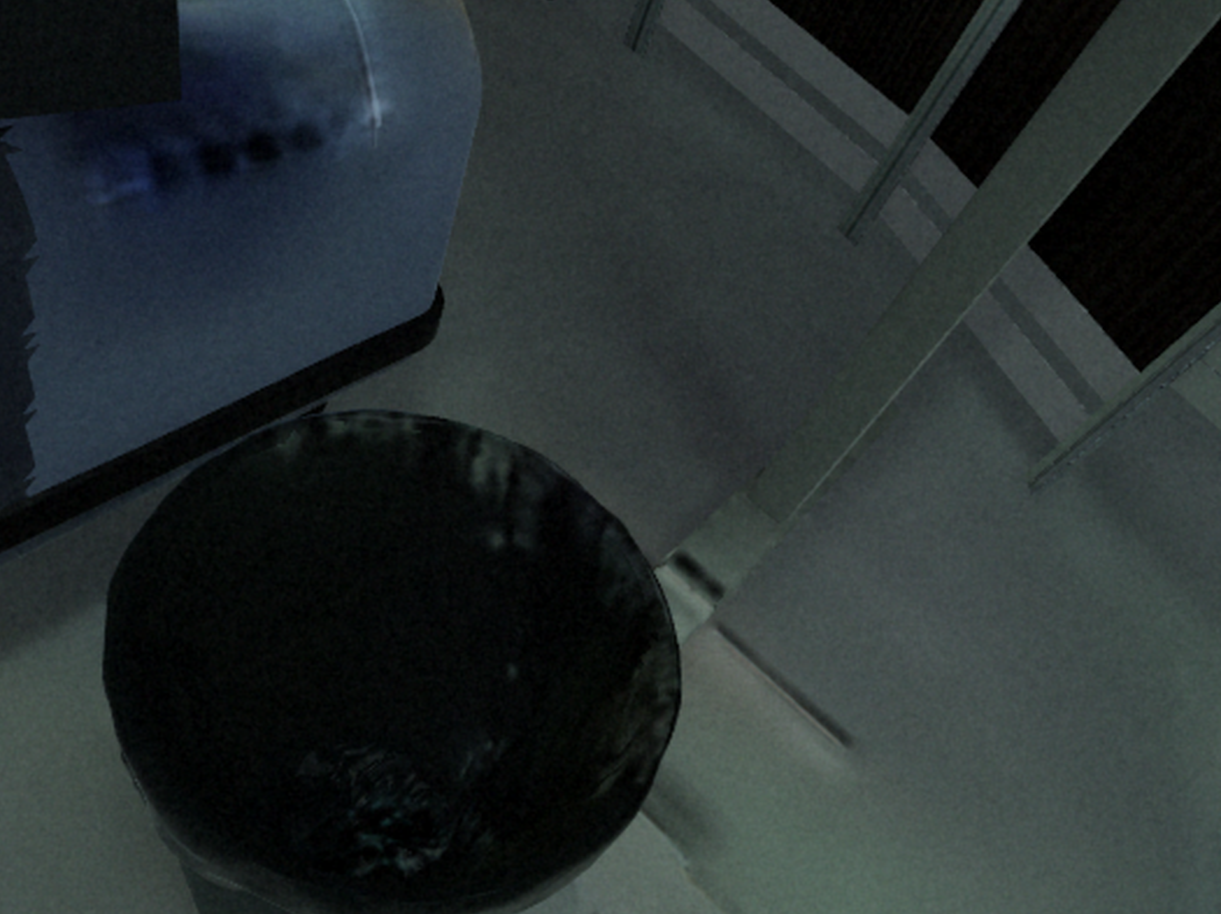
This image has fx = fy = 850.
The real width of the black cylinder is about twenty-three centimetres.
